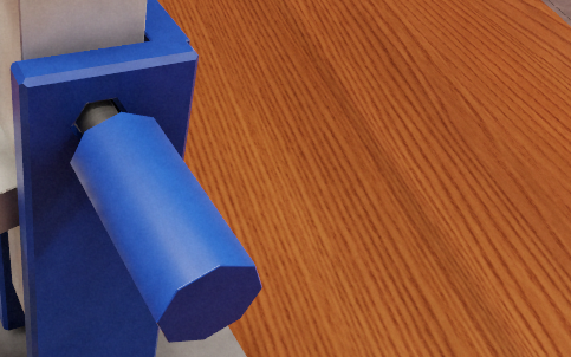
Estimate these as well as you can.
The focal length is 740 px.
Let me check the distance from the pin located at (128, 180) to the point at (20, 119).

approx. 2.7 cm

Is the point at (20, 119) further away from the camera than the point at (128, 286)? Yes or no?

no

Report the depth value at the pin located at (128, 180).

approx. 11.6 cm

please estimate depth for the point at (390, 182)

approx. 32.2 cm

Compute the depth of the point at (226, 44) in camera coordinates.

approx. 38.1 cm

If you measured straight from the point at (187, 289) to the point at (390, 182) with a ruler, what would you get?

approx. 22.6 cm

